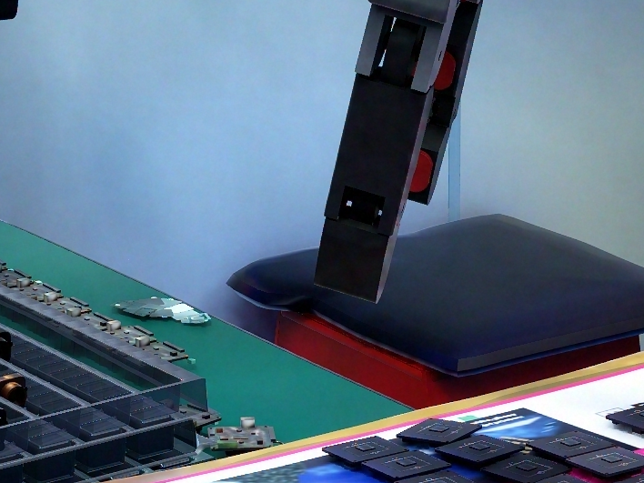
Input: the point at 338,93 further from lens than the circuit board at 598,464
True or false?
Output: true
Input: the point at 538,127 further from lens than the point at 629,405
True or false?
Output: true
Input: the point at 620,236 further from lens than the black seat cushion at 543,307
True or false?
Output: true
Input: the point at 250,384 further from lens than the point at 559,357
True or false?
Output: false
Input: How far from the black seat cushion at 543,307 is the circuit board at 598,464, in m? Reply in plain English.
Output: About 1.34 metres apart.
Input: If I drew a straight line from the point at 338,93 to the point at 559,357, how long would it be, in m? Reply in plain English.
Output: Just about 0.43 metres.
